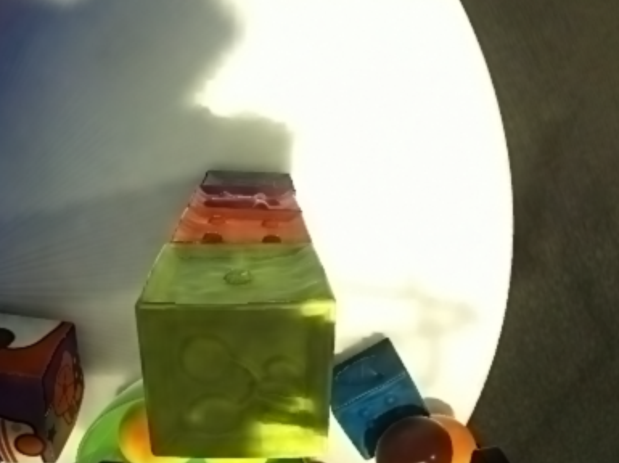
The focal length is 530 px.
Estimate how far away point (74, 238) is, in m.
0.351
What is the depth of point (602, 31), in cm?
137.2
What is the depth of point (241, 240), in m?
0.204
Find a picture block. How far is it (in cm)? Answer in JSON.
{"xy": [10, 393], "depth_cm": 28.0}
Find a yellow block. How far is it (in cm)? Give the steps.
Pixel: (209, 335)
Opposite edges: (140, 350), (334, 350)
Span in pixels = 334 - 140 = 194 px
True span ≈ 5.3 cm
Depth = focal length * true span / span in pixels = 530 * 5.3 / 194 = 14.5 cm
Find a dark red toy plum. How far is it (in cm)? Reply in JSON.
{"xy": [417, 441], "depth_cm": 28.4}
